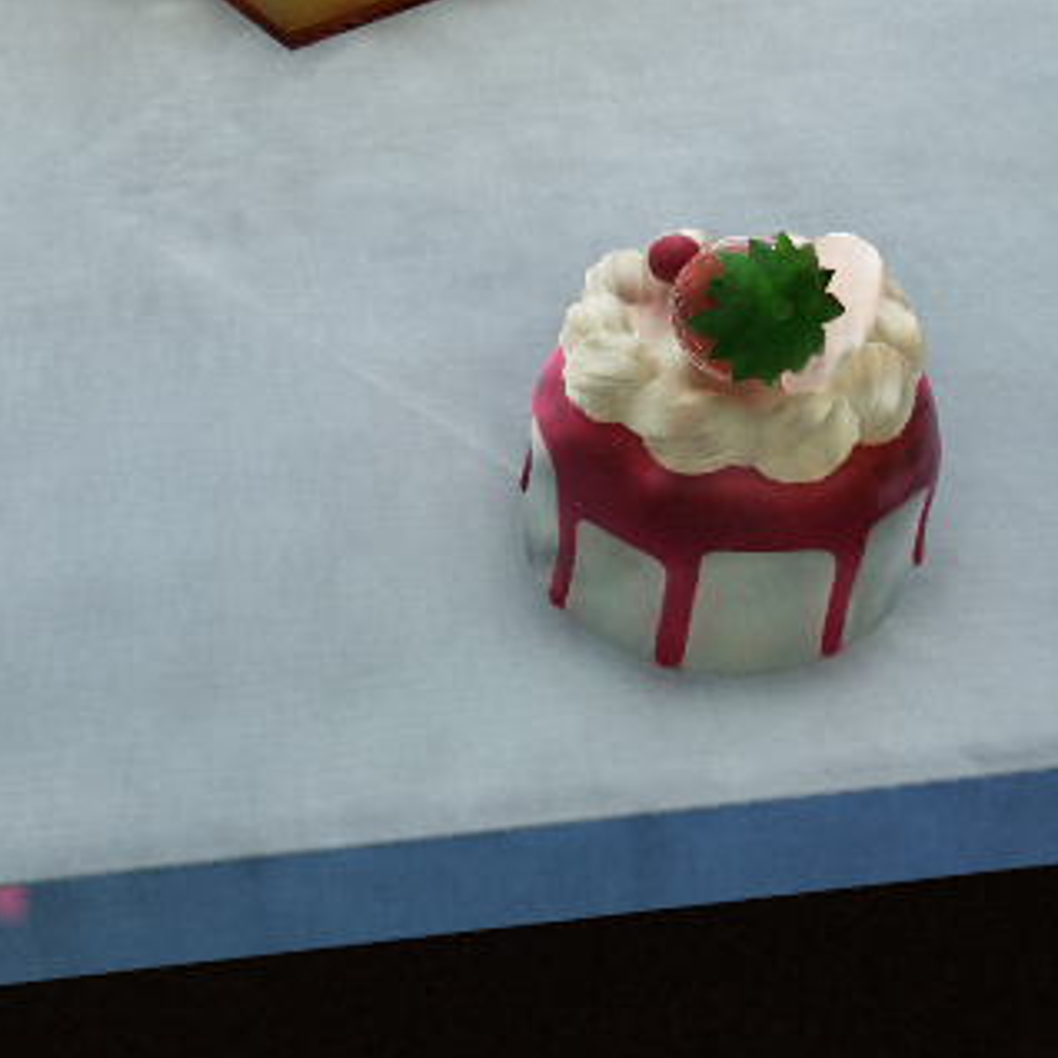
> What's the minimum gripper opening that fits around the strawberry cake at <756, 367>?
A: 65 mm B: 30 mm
A
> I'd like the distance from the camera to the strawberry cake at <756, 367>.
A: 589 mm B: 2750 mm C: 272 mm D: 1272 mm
C
